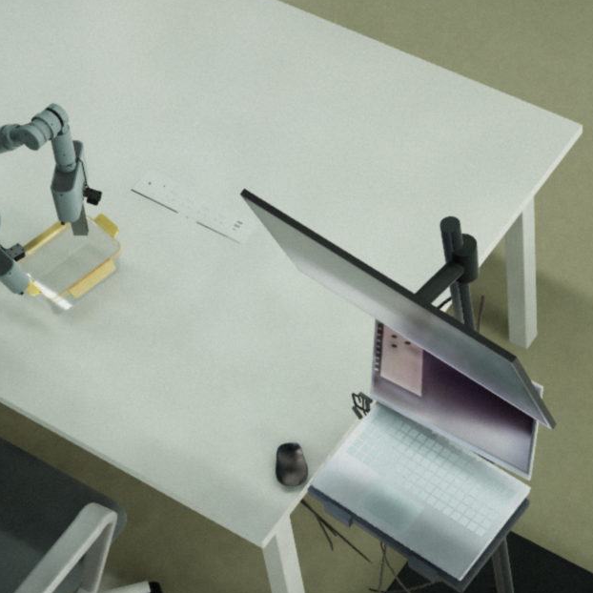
Depth reading at pixel (487, 529)? Tell me briefly. Answer: Depth: 4.10 m.
For the log: distance between pixel (18, 164) and pixel (112, 165)? Tell me briefly. Answer: About 0.21 m.
How far from the camera would you say pixel (479, 439) is? Answer in a sentence. Answer: That's 4.14 m.
Would you say pixel (131, 369) lies more than 8 m from where the camera is? (yes/no) Answer: no
what is distance of pixel (18, 164) to the camera
Tell me briefly. Answer: Around 4.91 m.
